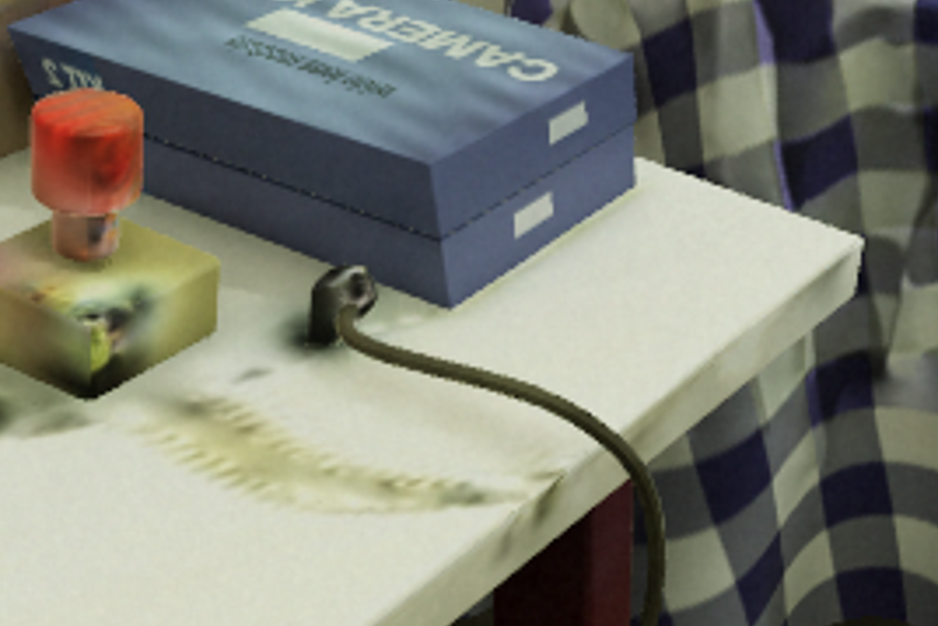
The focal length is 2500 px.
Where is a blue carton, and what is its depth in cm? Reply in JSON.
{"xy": [306, 113], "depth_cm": 96.5}
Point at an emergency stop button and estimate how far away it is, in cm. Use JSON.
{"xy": [82, 271], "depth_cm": 89.7}
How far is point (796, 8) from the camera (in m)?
1.37
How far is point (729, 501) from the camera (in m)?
1.44
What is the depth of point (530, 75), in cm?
102.9
